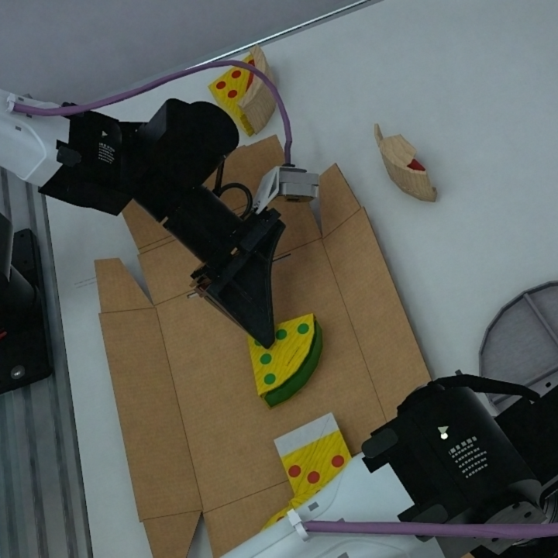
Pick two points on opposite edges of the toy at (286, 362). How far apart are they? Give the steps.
True size ≈ 7.5 cm
Edge pixels: (254, 373), (323, 351)
Size in the image = √((323 − 254)² + (373 − 351)²) = 72 px
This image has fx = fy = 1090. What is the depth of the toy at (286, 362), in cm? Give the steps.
Distance = focal length × true size ÷ size in the image = 1090 × 7.5 ÷ 72 = 113.5 cm
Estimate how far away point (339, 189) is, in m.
1.15
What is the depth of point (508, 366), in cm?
103.2
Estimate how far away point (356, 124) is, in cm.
123.3
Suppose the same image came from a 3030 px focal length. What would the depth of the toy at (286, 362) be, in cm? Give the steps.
Distance = focal length × true size ÷ size in the image = 3030 × 7.5 ÷ 72 = 315.6 cm
